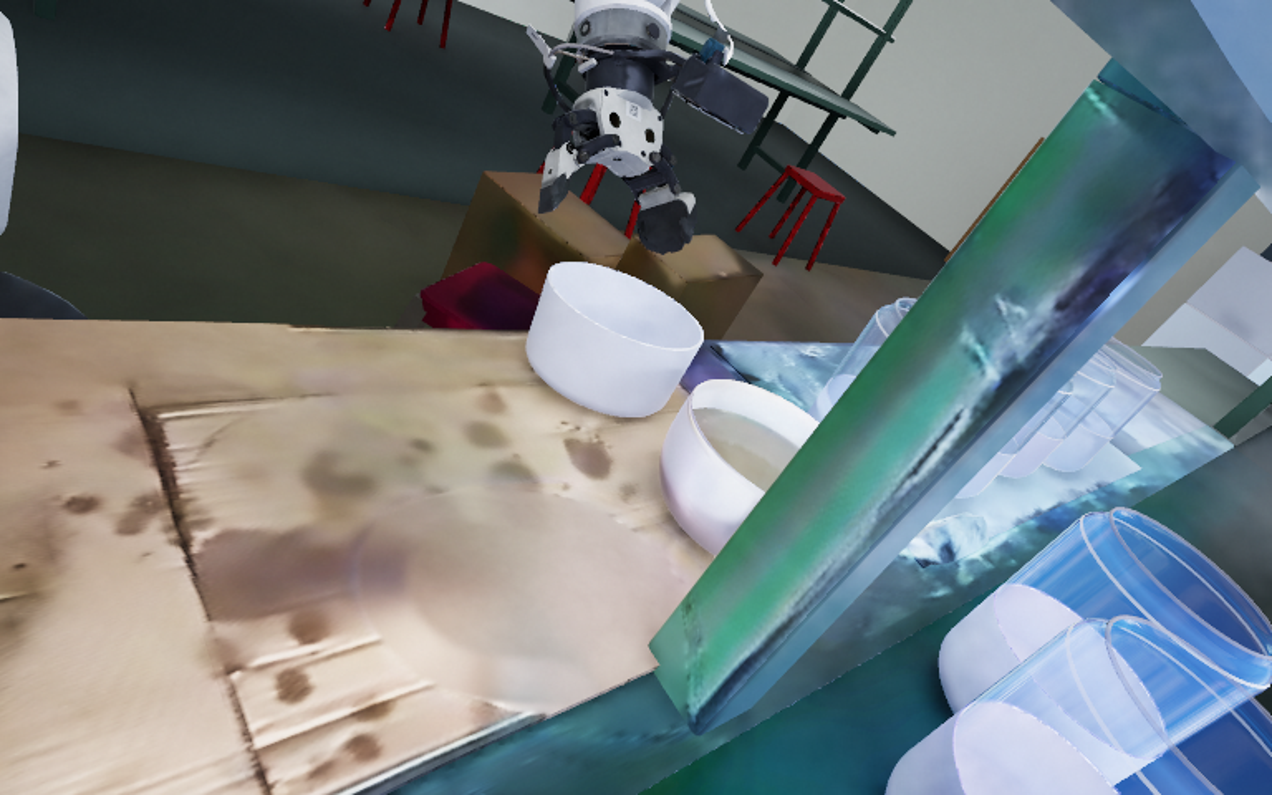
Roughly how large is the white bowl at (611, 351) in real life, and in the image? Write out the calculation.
Physical span ≈ 14.7 cm
Opposite edges: (537, 306), (680, 377)
Span in pixels = sqrt((680 - 537)^2 + (377 - 306)^2) = 160 px
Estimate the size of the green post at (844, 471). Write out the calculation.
Physical span ≈ 38.0 cm
Opposite edges: (659, 662), (1182, 127)
Span in pixels = sqrt((1182 - 659)^2 + (662 - 127)^2) = 748 px
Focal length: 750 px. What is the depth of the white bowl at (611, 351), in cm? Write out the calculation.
Distance = focal length * physical span / span in pixels = 750 * 14.7 / 160 = 68.9 cm
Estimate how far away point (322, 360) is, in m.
0.58
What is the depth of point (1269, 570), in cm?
130.2
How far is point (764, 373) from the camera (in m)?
0.96
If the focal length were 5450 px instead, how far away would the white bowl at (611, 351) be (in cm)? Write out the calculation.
Distance = focal length * physical span / span in pixels = 5450 * 14.7 / 160 = 500.7 cm
